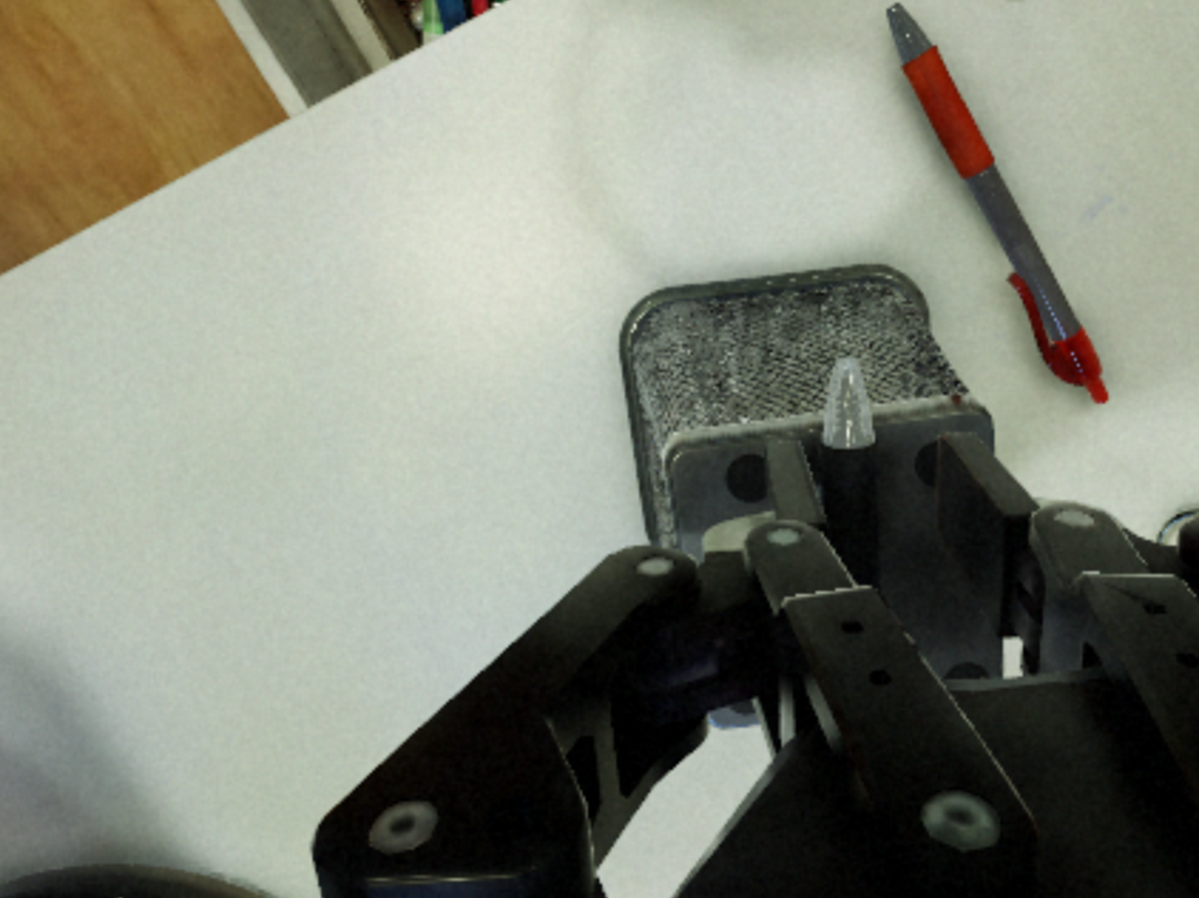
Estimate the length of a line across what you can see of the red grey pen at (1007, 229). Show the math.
True size ~ 14.0 cm
Edges: (895, 4), (1094, 403)
Size in pixels = sqrt((1094 - 895)**2 + (403 - 4)**2) = 446 px
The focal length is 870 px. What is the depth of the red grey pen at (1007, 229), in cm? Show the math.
Distance from the camera = focal length * true size / size in pixels = 870 * 14.0 / 446 = 27.3 cm
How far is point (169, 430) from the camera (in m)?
0.28
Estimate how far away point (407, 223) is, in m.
0.27
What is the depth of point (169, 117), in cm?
93.4
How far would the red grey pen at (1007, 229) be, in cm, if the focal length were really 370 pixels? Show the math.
Distance from the camera = focal length * true size / size in pixels = 370 * 14.0 / 446 = 11.6 cm
